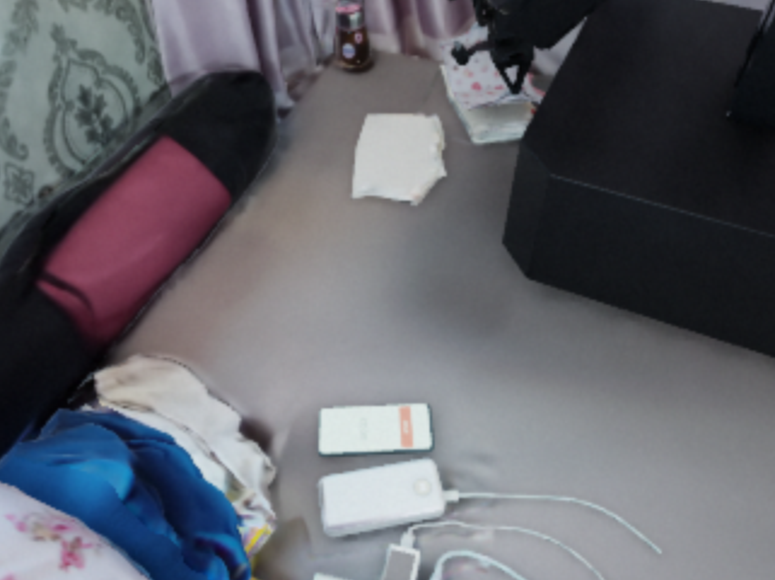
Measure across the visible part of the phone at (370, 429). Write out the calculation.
Real span ≈ 15.3 cm
Edge pixels: (318, 432), (431, 427)
Span in the image = √((431 - 318)² + (432 - 427)²) = 113 px
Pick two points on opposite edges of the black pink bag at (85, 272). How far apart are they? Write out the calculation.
Real span ≈ 21.1 cm
Edge pixels: (29, 218), (134, 319)
Span in the image = √((134 - 29)² + (319 - 218)²) = 146 px
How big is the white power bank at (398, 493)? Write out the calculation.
Real span ≈ 15.1 cm
Edge pixels: (321, 508), (441, 486)
Span in the image = √((441 - 321)² + (508 - 486)²) = 122 px
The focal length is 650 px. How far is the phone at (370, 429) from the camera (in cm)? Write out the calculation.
Depth = focal length · real span / span in the image = 650 · 15.3 / 113 = 88.0 cm
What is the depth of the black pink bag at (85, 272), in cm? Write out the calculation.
Depth = focal length · real span / span in the image = 650 · 21.1 / 146 = 93.9 cm
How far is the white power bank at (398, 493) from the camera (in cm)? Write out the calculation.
Depth = focal length · real span / span in the image = 650 · 15.1 / 122 = 80.5 cm
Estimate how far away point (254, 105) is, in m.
1.203
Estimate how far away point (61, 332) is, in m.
0.914
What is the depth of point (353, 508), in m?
0.799
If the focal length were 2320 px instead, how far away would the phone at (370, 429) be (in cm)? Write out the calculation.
Depth = focal length · real span / span in the image = 2320 · 15.3 / 113 = 314.1 cm
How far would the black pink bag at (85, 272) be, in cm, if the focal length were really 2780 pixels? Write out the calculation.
Depth = focal length · real span / span in the image = 2780 · 21.1 / 146 = 401.8 cm
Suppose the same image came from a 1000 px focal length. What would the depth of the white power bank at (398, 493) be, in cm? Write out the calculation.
Depth = focal length · real span / span in the image = 1000 · 15.1 / 122 = 123.8 cm
